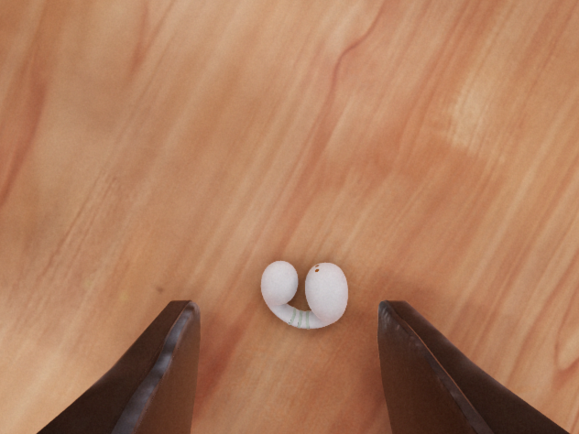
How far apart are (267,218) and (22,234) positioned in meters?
0.083

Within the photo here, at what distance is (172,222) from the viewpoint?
0.342 feet

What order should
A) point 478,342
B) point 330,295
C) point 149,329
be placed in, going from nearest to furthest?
point 149,329, point 330,295, point 478,342

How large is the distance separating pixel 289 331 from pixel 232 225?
0.136ft

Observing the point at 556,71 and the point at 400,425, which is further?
the point at 556,71

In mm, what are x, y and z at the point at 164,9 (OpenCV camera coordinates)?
(-42, -69, 99)

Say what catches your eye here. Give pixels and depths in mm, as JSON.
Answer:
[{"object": "white wireless earbud", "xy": [284, 287], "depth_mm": 95}]

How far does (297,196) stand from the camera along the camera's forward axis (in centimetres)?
10.6

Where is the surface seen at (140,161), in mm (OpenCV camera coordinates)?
(-51, -19, 102)

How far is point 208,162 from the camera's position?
0.340ft

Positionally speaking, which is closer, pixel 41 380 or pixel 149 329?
pixel 149 329

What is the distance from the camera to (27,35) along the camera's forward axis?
0.319ft

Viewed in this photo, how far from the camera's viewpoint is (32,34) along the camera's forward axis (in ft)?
0.319

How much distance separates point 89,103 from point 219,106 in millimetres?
44

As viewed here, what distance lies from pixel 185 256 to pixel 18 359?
0.068 m

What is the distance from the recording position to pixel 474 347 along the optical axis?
0.113 m

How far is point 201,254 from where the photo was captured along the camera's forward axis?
0.347ft

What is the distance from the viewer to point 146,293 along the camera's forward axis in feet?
0.346
